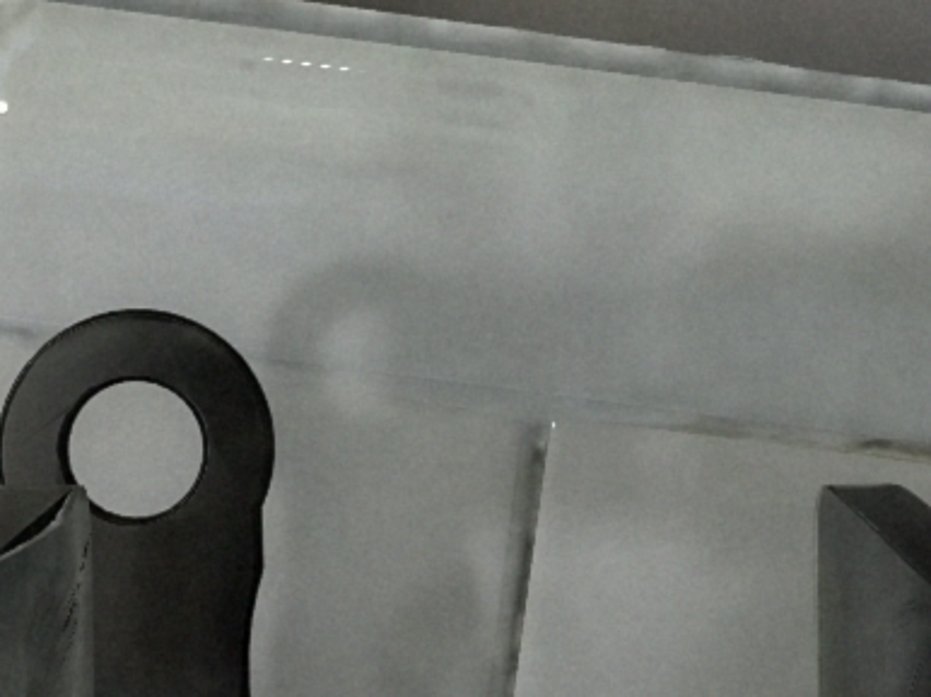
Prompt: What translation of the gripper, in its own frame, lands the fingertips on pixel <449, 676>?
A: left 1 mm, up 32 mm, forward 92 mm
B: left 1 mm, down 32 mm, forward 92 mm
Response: B

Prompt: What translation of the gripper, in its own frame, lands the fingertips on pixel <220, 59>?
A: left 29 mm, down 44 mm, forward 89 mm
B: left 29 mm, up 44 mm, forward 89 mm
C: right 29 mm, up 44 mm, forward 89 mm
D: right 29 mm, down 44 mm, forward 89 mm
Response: B

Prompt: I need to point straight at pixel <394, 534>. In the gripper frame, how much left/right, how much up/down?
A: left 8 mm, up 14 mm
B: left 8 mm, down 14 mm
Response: B

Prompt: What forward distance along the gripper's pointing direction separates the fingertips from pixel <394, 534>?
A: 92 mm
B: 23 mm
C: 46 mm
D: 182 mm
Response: A

